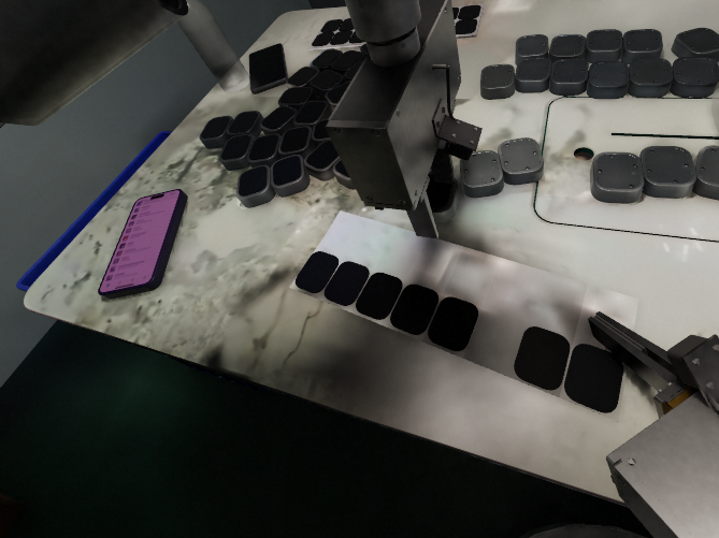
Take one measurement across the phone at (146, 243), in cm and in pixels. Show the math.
Real size: about 16.4 cm
Edge pixels: (125, 296), (169, 191)
Apparent size = sqrt((169 - 125)^2 + (296 - 191)^2) = 114 px
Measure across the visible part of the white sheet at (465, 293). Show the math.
Real size: about 32.6 cm
Edge pixels: (324, 236), (603, 349)
Apparent size = sqrt((603 - 324)^2 + (349 - 236)^2) = 301 px
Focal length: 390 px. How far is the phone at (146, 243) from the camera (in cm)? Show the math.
Depth = focal length * real size / apparent size = 390 * 16.4 / 114 = 56.1 cm
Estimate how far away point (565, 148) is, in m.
0.499
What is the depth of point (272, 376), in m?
0.395
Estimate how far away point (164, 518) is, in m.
1.001
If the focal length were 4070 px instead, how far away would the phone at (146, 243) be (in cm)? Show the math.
Depth = focal length * real size / apparent size = 4070 * 16.4 / 114 = 585.5 cm
